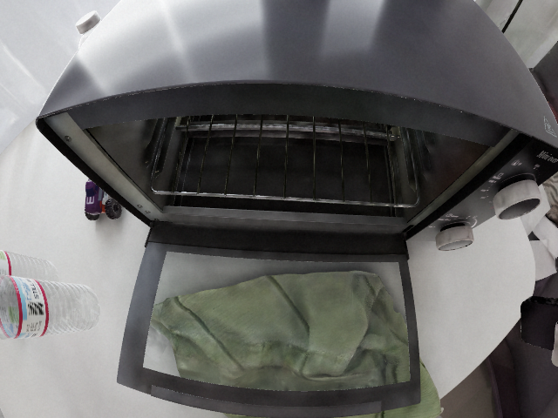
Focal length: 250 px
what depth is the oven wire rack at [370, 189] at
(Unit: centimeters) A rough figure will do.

19 cm

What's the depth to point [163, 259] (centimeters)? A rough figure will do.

23 cm

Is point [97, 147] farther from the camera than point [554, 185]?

No

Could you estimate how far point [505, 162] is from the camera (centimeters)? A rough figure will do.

10 cm

